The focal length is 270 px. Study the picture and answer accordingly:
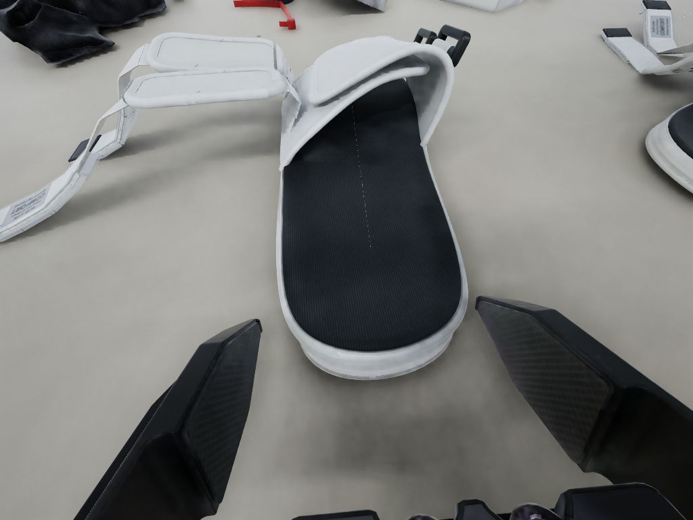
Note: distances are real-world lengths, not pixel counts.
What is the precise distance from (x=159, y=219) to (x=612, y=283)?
0.252m

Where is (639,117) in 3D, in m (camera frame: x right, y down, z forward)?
(0.237, -0.115, 0.215)

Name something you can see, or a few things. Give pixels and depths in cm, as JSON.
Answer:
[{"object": "white sandal", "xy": [359, 240], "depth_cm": 11.7}, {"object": "red strip", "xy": [239, 4], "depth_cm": 41.5}]

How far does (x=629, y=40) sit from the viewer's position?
294 mm

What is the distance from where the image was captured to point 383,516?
0.285 ft

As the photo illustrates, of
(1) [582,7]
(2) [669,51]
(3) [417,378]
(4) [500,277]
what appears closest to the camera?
(3) [417,378]

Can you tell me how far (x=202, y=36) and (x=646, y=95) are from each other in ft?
1.191

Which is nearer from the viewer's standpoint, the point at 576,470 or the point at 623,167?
the point at 576,470

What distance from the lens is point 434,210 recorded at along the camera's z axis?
0.127 m

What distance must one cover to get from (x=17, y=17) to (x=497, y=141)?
476 mm

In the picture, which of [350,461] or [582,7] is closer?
[350,461]

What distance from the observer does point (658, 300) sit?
0.127 meters

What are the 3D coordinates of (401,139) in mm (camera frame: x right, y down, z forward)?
(34, -74, 163)

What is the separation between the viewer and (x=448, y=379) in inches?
4.31

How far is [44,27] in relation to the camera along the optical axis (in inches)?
11.00

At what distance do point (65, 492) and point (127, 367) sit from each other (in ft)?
0.134

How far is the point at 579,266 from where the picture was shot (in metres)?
0.138

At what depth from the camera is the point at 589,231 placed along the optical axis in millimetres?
151
